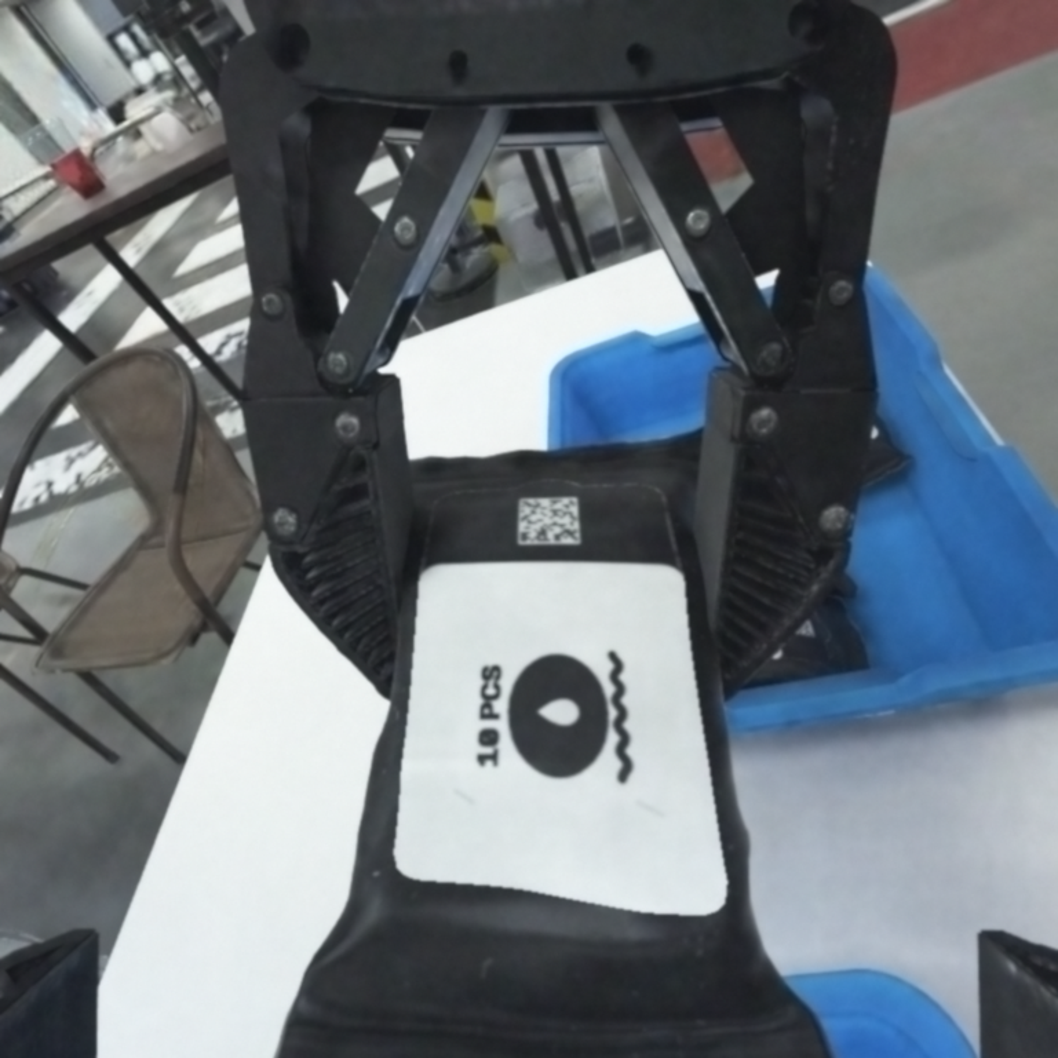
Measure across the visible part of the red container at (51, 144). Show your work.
True size ≈ 8.3 cm
Edge pixels: (35, 155), (70, 133)
Apparent size = √((70 − 35)² + (155 − 133)²) = 41 px
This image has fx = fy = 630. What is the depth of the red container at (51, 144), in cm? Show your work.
Distance from the camera = focal length × true size / apparent size = 630 × 8.3 / 41 = 127.5 cm
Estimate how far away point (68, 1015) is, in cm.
7.0
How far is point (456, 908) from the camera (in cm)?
11.2
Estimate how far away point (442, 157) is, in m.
0.099
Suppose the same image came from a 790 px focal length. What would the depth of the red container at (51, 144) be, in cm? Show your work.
Distance from the camera = focal length × true size / apparent size = 790 × 8.3 / 41 = 159.9 cm
